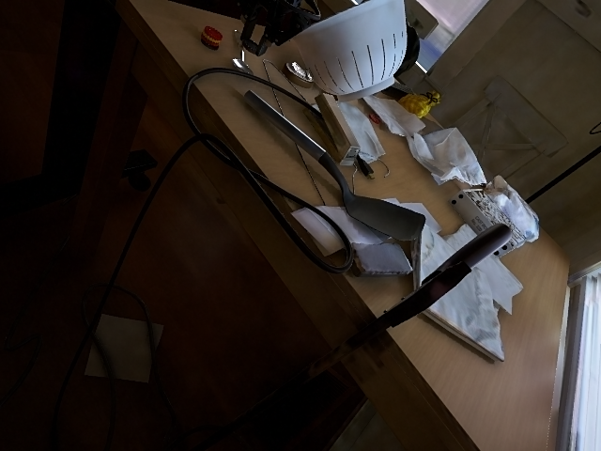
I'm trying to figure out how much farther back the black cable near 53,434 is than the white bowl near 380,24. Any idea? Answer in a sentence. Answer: The distance from the camera to the black cable near 53,434 exceeds that to the white bowl near 380,24 by 13.2 cm.
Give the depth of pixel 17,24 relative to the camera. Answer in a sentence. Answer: Pixel 17,24 lies at roughly 149.2 cm from the camera.
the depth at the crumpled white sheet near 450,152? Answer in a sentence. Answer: The depth of the crumpled white sheet near 450,152 is 86.5 cm.
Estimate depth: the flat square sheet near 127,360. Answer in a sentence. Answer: The flat square sheet near 127,360 has a depth from the camera of 94.7 cm.
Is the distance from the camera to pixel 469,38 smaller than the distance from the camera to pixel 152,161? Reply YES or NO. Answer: NO
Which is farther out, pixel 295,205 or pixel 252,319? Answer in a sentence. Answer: Of pixel 295,205 and pixel 252,319, the camera is farther from pixel 252,319.
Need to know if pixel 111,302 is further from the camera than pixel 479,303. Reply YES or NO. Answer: YES
